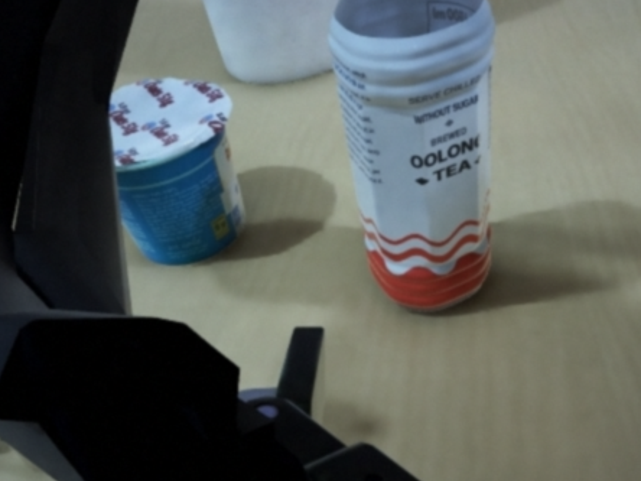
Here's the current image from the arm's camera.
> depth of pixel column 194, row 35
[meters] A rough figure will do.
About 0.68 m.
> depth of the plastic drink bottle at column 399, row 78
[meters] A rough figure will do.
About 0.25 m.
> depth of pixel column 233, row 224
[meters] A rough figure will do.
About 0.41 m.
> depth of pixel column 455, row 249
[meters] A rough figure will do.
About 0.31 m.
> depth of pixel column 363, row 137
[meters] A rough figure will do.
About 0.28 m.
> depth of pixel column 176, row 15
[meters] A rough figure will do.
About 0.72 m.
